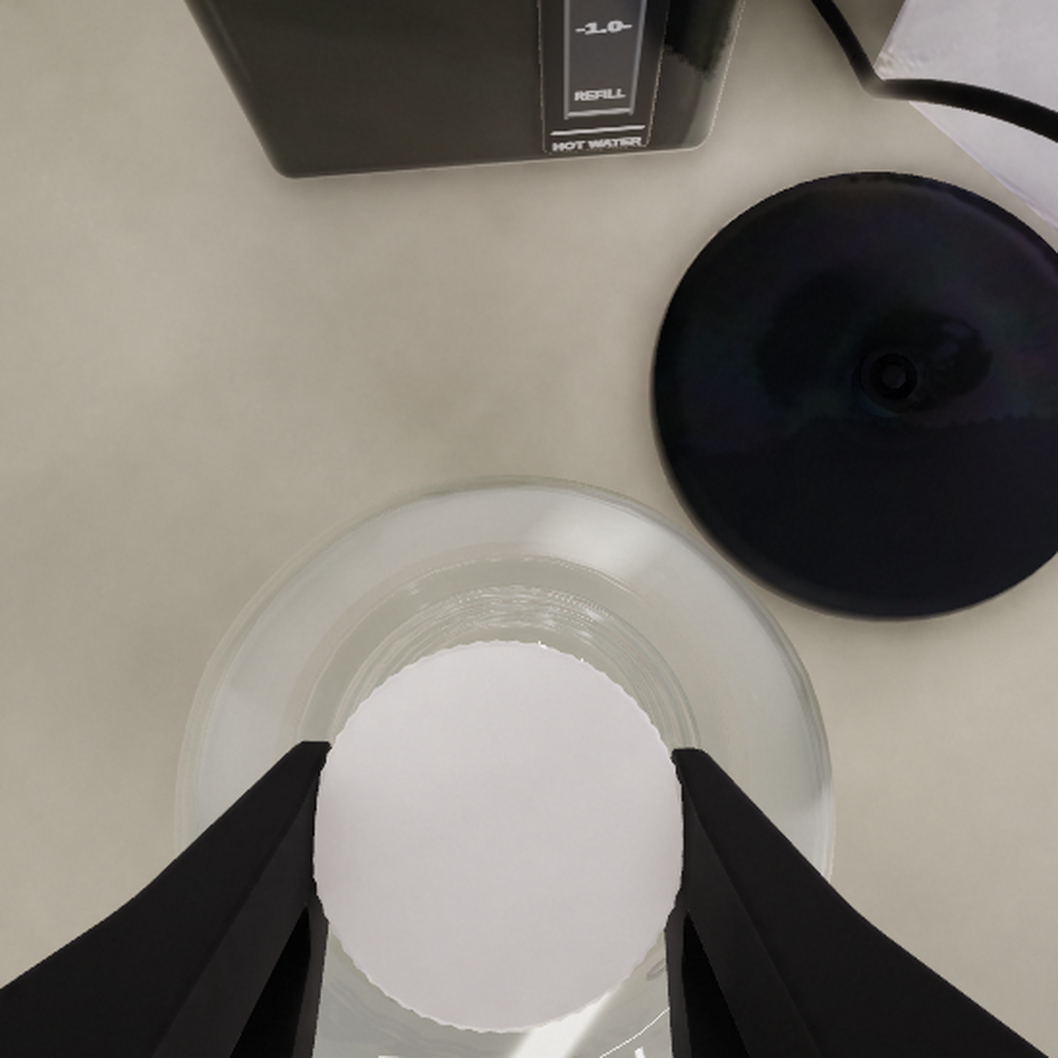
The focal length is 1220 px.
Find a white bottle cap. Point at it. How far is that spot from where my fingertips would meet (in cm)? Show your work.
Where the fingertips would meet: at (500, 796), depth ~ 11.5 cm
White bottle cap: at (499, 827), depth ~ 10.3 cm
Forward = object depth - fingertip depth = 10.3 - 11.5 = -1.2 cm
Right of the fingertips ~ 0.0 cm
Down from the fingertips ~ -0.1 cm
Distance = sqrt(forward**2 + right**2 + down**2) = sqrt((-1.2)**2 + 0.0**2 + (-0.1)**2) = 1.2 cm
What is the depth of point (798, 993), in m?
0.069
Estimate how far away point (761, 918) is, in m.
0.078
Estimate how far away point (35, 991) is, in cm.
6.7
